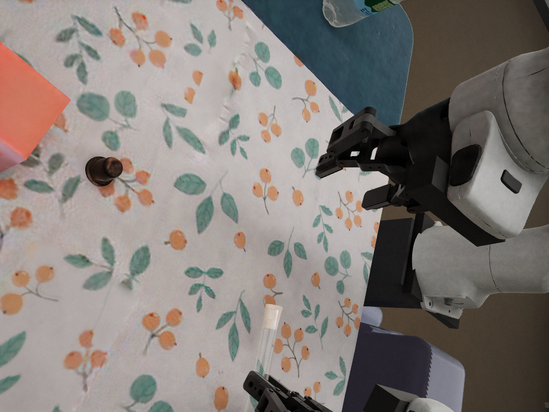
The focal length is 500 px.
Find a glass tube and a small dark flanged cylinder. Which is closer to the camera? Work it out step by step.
Glass tube: pixel (271, 326), depth: about 56.5 cm
Small dark flanged cylinder: pixel (97, 167), depth: about 50.6 cm
Compare the depths: 50.6 < 56.5
Answer: small dark flanged cylinder
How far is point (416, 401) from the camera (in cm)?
41.6
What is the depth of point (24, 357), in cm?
45.7
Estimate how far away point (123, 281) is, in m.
0.534
